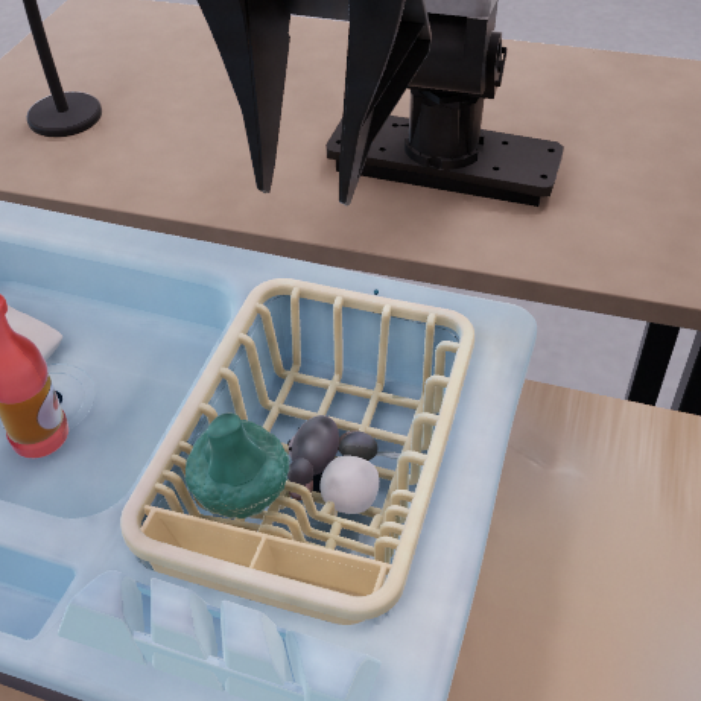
Between the red bottle @ (35, 423) and the green toy broccoli @ (256, 459), which is at greater depth?
the red bottle

Pixel (359, 279) and pixel (282, 625): which is further from the camera?
pixel (359, 279)

Looking at this photo, what's the depth of the yellow dish rack @ (324, 590), in millimetres?
385 mm

Roughly how much farther back than pixel (396, 90) is pixel (352, 330), in millimetres?
159 mm

Camera distance of pixel (330, 192), in millimetres?
768 mm

